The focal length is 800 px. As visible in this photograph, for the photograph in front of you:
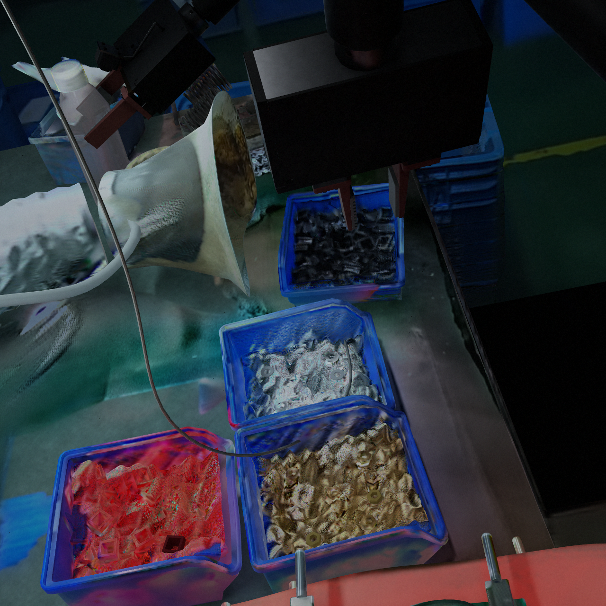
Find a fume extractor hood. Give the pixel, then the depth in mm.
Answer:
[152, 200], 758 mm

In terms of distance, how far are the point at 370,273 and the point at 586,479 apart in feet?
1.705

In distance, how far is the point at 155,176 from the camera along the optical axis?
76.4 cm

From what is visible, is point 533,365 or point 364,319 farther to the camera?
point 533,365

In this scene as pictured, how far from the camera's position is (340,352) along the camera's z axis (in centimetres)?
70.9

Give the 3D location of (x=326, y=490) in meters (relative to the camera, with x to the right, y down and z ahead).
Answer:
(0.018, 0.140, 0.602)

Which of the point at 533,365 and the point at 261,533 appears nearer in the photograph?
the point at 261,533

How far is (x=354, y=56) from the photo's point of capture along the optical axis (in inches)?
17.75

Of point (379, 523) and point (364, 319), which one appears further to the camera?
point (364, 319)

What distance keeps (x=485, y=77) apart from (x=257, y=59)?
136mm

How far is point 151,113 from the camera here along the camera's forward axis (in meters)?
0.891

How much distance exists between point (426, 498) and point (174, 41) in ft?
1.816

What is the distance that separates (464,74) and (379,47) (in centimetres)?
6.0

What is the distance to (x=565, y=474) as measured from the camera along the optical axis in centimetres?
108.5

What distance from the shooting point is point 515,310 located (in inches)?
52.28

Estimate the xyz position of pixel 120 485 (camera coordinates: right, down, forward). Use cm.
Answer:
(-14.1, 14.2, 62.2)

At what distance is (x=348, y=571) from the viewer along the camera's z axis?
551 millimetres

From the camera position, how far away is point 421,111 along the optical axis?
494mm
